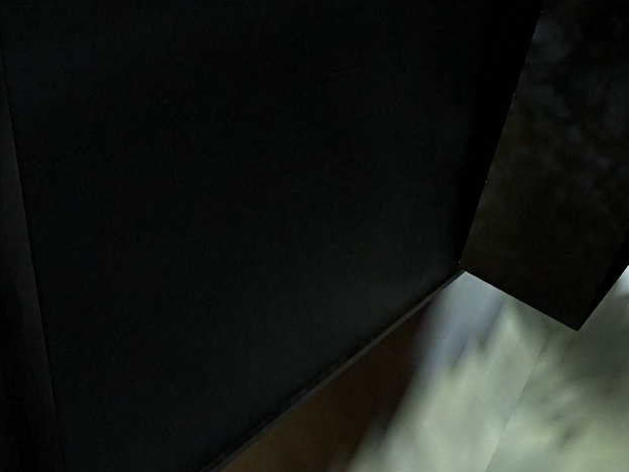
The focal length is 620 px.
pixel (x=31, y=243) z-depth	1.25 m.
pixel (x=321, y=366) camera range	2.65 m.
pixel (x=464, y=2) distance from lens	2.16 m.
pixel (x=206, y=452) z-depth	2.20 m.
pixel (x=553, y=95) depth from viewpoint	2.83 m.
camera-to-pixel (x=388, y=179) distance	2.33 m.
